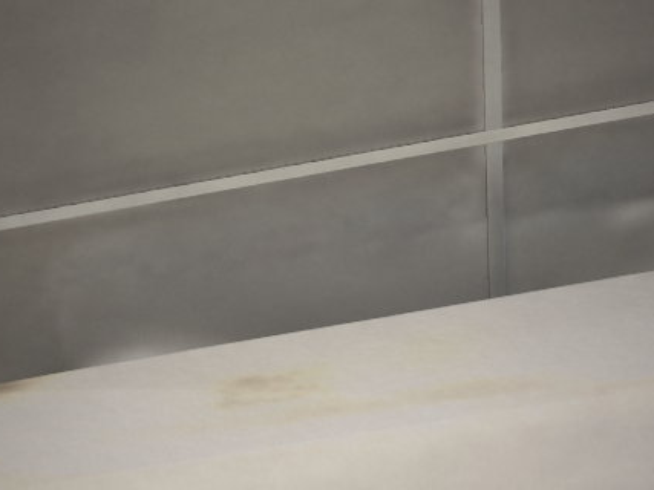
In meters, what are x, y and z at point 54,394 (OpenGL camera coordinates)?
(-0.059, -0.032, -0.473)

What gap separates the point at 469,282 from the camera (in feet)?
1.854

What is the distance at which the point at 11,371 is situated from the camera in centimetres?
55.3

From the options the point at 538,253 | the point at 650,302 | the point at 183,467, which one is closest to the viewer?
the point at 183,467

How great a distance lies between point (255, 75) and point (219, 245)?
0.051m

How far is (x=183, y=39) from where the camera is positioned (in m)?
0.498

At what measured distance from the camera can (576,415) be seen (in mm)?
465

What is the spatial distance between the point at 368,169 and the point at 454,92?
2.9cm

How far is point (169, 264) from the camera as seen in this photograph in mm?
540

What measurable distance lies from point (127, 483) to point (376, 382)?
58mm

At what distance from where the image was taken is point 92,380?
0.477 metres

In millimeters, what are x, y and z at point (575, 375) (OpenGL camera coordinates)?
(53, -28, -471)

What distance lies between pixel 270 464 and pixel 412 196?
109mm

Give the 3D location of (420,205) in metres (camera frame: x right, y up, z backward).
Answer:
(0.023, 0.010, -0.545)

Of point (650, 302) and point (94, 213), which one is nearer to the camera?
point (650, 302)

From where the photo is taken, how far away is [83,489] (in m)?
0.452

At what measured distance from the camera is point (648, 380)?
47.0 centimetres

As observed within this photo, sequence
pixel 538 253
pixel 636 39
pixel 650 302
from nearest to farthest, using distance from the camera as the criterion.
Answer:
pixel 650 302 → pixel 636 39 → pixel 538 253

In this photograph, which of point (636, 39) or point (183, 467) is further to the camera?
point (636, 39)

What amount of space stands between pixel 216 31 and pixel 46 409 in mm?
96

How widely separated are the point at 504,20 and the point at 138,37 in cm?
8.6

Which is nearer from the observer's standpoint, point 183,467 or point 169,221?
point 183,467

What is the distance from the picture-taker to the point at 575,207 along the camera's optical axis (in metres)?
0.556
